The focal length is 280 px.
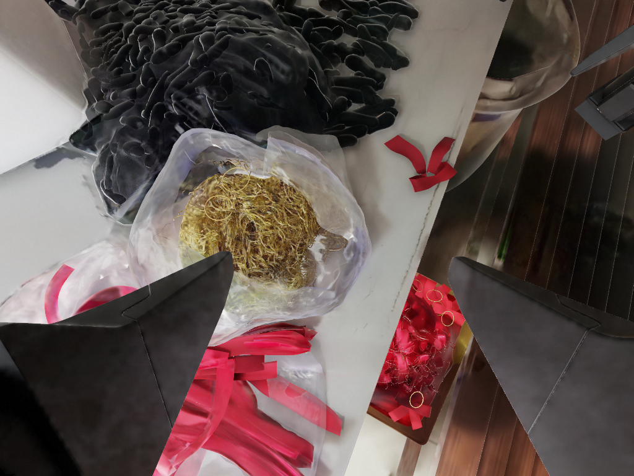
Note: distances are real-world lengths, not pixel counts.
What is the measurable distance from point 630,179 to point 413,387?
2.318 feet

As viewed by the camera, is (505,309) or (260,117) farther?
(260,117)

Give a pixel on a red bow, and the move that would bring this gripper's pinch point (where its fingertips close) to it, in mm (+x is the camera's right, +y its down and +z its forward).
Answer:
[423,183], offset (126, -81, 240)

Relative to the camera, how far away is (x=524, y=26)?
64.7 cm

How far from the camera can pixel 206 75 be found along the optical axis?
30.1cm

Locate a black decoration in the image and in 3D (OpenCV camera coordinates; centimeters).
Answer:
(404,8), at (13.0, -33.9, 40.8)

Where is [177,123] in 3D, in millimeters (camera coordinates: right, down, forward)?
(-163, -134, 322)

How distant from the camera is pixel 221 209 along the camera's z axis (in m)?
0.300

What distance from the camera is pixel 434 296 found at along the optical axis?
1.787 feet

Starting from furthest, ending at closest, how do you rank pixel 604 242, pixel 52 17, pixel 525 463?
pixel 604 242
pixel 525 463
pixel 52 17

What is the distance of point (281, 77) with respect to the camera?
318mm

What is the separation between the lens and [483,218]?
77.3cm

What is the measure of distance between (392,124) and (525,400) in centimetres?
36.4

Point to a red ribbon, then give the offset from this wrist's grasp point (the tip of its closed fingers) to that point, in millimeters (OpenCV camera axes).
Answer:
(332, 425), offset (7, 192, 189)

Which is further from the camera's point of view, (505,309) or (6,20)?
(6,20)

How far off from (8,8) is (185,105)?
20.2 cm

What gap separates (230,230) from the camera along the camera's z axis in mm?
293

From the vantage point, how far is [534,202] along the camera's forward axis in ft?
2.024

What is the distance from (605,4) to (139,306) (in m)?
1.236

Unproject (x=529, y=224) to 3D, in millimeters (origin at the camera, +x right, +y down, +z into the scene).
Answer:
(467, -31, 606)
